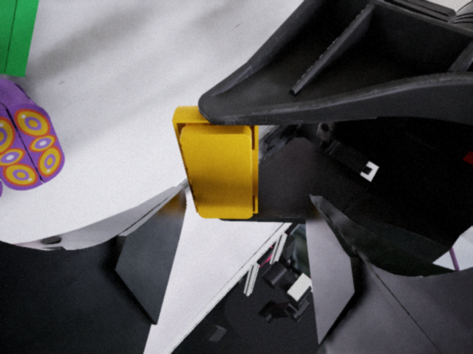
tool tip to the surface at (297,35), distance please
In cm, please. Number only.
6.8
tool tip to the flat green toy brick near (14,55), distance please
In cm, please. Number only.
13.6
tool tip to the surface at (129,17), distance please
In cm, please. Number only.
17.3
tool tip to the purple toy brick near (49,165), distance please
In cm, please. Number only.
15.0
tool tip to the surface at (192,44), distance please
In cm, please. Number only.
20.5
